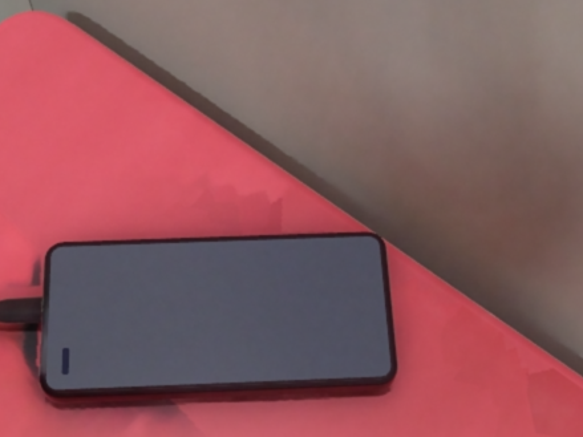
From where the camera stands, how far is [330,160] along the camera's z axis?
527 mm

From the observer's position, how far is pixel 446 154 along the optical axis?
0.453 meters

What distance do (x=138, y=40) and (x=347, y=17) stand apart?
0.175 m

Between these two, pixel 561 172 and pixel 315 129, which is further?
pixel 315 129

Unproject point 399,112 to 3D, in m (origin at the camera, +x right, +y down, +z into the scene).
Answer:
(0.045, -0.044, 0.452)

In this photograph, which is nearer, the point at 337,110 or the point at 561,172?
the point at 561,172

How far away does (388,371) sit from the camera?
0.468 m

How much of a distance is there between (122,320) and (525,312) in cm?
19.0

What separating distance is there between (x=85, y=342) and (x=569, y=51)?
0.786ft

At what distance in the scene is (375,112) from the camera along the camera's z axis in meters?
0.465

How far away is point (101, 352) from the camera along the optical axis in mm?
467

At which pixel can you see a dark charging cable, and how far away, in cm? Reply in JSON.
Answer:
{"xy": [7, 314], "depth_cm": 47.7}

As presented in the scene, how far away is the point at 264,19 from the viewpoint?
467mm

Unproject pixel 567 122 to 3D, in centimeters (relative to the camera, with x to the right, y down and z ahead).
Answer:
(9.8, -3.4, 38.4)

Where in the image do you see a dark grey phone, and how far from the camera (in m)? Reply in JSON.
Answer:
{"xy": [138, 328], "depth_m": 0.473}

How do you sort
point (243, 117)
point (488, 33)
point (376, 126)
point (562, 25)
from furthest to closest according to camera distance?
point (243, 117)
point (376, 126)
point (488, 33)
point (562, 25)

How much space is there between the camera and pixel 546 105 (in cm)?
38.4

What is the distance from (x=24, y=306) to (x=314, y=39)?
0.568ft

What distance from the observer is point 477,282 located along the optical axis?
1.717 ft
